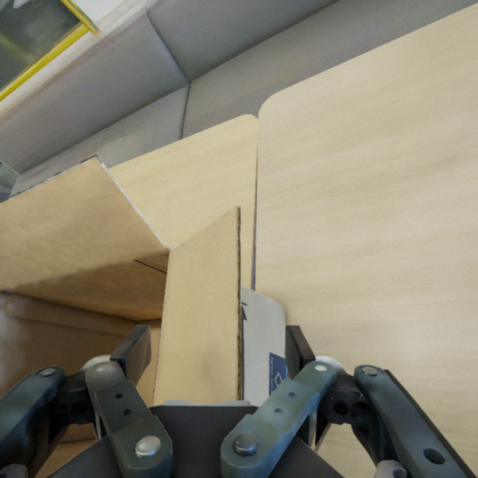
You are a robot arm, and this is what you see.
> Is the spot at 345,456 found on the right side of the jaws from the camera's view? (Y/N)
Y
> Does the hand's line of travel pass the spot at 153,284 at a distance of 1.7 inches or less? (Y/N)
N
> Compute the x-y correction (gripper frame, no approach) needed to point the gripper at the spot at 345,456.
Right 5.6 inches; down 9.6 inches
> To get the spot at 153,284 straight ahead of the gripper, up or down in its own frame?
Down
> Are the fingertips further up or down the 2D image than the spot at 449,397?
Up
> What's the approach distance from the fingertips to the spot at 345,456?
About 6.4 inches
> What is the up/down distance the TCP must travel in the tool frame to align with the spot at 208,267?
Up 1.1 inches
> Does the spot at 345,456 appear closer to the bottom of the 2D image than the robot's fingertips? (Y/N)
Y
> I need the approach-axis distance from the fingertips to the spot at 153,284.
About 8.3 inches
